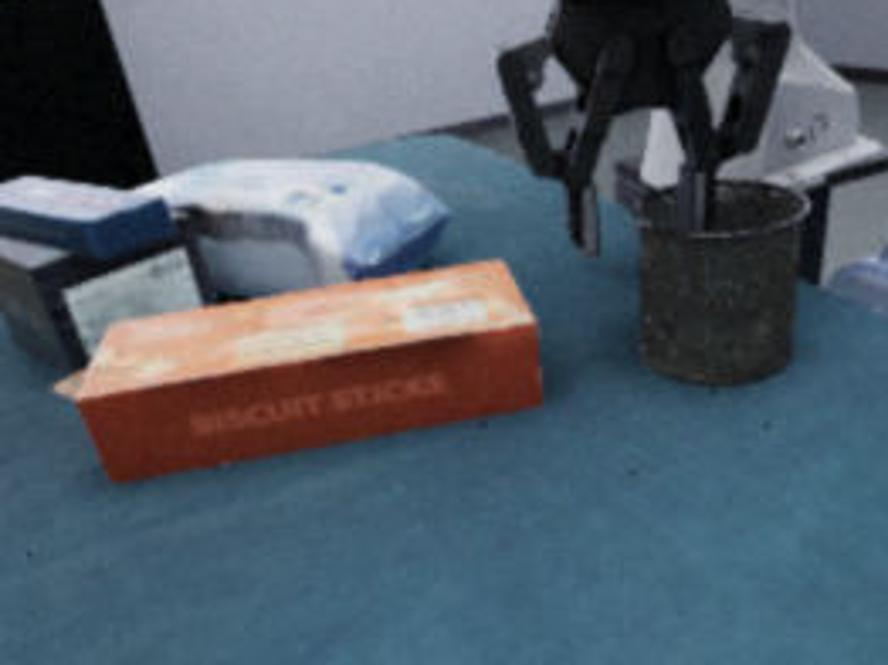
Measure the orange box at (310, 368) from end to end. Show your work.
Real size ≈ 21.9 cm
Edges: (78, 410), (538, 327)
Size in the image = √((538 − 78)² + (410 − 327)²) = 467 px
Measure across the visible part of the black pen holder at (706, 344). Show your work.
Real size ≈ 7.7 cm
Edges: (641, 283), (796, 283)
Size in the image = 796 − 641 = 155 px
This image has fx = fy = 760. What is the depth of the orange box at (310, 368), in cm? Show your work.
Depth = focal length × real size ÷ size in the image = 760 × 21.9 ÷ 467 = 35.6 cm
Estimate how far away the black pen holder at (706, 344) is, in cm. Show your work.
Depth = focal length × real size ÷ size in the image = 760 × 7.7 ÷ 155 = 37.8 cm
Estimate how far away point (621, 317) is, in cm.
47.8
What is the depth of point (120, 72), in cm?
177.9
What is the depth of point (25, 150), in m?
1.741
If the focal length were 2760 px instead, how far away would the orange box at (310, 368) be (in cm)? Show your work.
Depth = focal length × real size ÷ size in the image = 2760 × 21.9 ÷ 467 = 129.4 cm
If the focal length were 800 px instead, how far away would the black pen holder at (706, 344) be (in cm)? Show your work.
Depth = focal length × real size ÷ size in the image = 800 × 7.7 ÷ 155 = 39.7 cm
